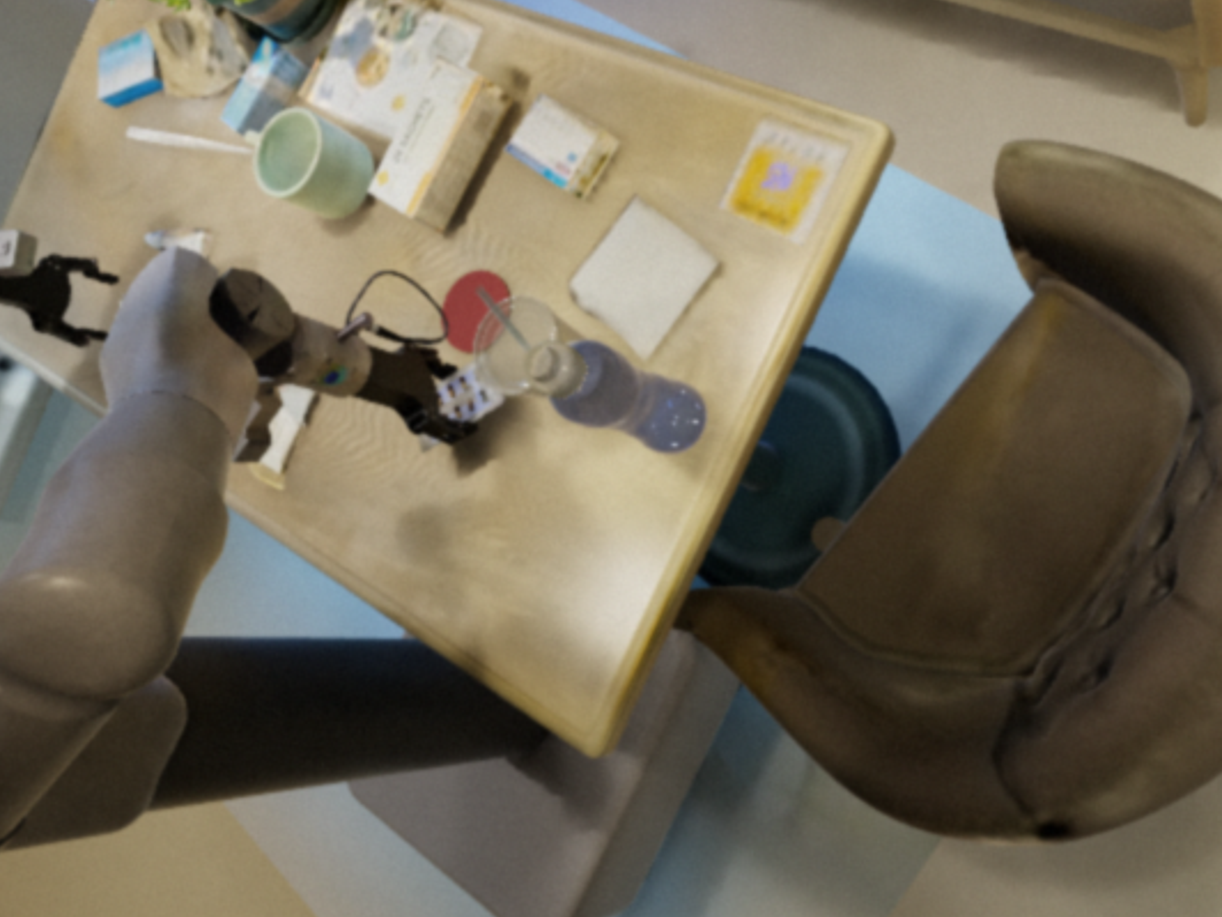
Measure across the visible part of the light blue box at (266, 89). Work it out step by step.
Physical size ≈ 10.9 cm
Edges: (240, 133), (288, 53)
Apparent size = √((288 - 240)² + (133 - 53)²) = 93 px
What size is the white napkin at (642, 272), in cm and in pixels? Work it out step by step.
Physical size ≈ 11.9 cm
Edges: (603, 323), (678, 227)
Apparent size = √((678 - 603)² + (323 - 227)²) = 122 px
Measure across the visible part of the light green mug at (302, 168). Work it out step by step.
Physical size ≈ 9.8 cm
Edges: (284, 200), (330, 122)
Apparent size = √((330 - 284)² + (200 - 122)²) = 91 px
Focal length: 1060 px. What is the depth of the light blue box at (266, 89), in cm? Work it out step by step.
Distance from the camera = focal length · physical size / apparent size = 1060 · 10.9 / 93 = 124.2 cm
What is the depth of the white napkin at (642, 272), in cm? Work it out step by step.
Distance from the camera = focal length · physical size / apparent size = 1060 · 11.9 / 122 = 103.4 cm
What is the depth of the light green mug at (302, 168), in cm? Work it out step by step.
Distance from the camera = focal length · physical size / apparent size = 1060 · 9.8 / 91 = 114.2 cm
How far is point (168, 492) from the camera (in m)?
0.589
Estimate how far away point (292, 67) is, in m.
1.249
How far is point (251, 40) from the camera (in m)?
1.306
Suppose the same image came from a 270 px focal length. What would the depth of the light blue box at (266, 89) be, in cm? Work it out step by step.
Distance from the camera = focal length · physical size / apparent size = 270 · 10.9 / 93 = 31.6 cm
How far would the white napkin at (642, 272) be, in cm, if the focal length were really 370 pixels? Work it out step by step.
Distance from the camera = focal length · physical size / apparent size = 370 · 11.9 / 122 = 36.1 cm
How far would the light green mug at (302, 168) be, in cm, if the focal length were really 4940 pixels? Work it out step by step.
Distance from the camera = focal length · physical size / apparent size = 4940 · 9.8 / 91 = 532.0 cm
